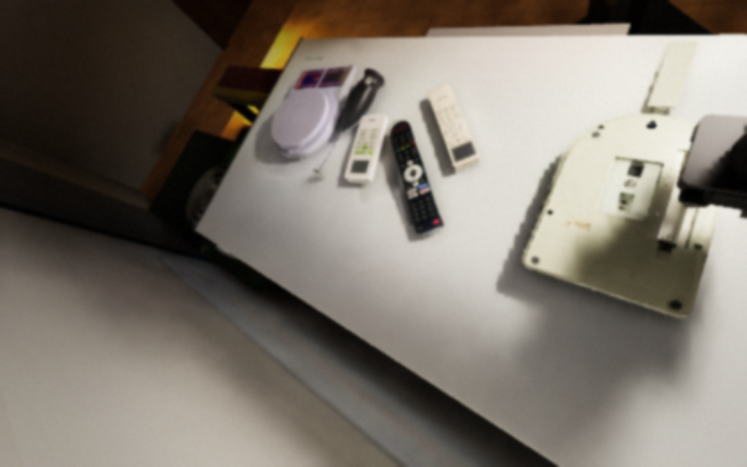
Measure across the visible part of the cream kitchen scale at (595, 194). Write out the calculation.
Real size ≈ 22.4 cm
Opposite edges: (604, 293), (662, 115)
Apparent size = sqrt((662 - 604)^2 + (293 - 115)^2) = 187 px
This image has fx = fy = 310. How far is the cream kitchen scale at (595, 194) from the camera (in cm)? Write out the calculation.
Distance from the camera = focal length * real size / apparent size = 310 * 22.4 / 187 = 37.1 cm
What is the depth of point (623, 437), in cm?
31.8
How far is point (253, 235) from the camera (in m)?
0.653
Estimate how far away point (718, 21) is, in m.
1.153
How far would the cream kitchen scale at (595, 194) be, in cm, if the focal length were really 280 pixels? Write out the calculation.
Distance from the camera = focal length * real size / apparent size = 280 * 22.4 / 187 = 33.5 cm
